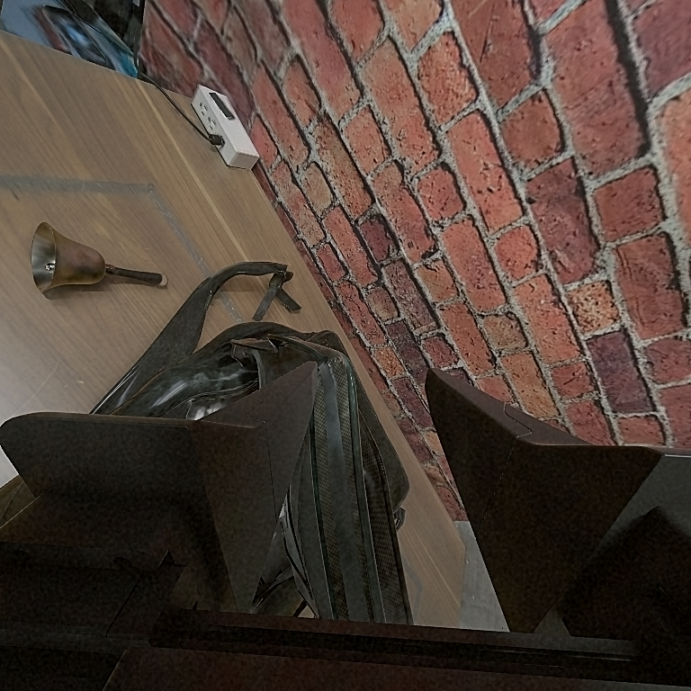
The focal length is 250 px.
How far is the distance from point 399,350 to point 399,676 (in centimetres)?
64.4

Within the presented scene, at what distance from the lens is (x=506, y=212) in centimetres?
42.5

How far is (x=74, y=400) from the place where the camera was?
0.283 metres

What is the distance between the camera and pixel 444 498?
83.3cm

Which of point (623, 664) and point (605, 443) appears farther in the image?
point (605, 443)

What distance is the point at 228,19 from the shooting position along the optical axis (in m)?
0.486

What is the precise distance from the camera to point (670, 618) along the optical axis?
0.033 m

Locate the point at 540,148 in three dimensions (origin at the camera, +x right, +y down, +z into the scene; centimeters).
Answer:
(29.1, -29.4, 37.0)

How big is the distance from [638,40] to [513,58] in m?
0.127

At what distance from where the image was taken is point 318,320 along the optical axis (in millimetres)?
632

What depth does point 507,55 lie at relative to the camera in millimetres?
337

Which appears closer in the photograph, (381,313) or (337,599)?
(337,599)

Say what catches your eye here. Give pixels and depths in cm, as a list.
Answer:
- metal hand bell (85,263): 28.6 cm
- white power outlet box (209,106): 51.2 cm

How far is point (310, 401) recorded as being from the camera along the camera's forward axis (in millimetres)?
95

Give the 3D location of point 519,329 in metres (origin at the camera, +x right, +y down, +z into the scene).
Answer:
(0.348, -0.031, 0.494)

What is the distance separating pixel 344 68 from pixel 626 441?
91.2 cm

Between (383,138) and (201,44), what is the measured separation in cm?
48.1

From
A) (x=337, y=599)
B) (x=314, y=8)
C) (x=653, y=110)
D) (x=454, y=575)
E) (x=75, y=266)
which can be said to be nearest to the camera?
(x=337, y=599)
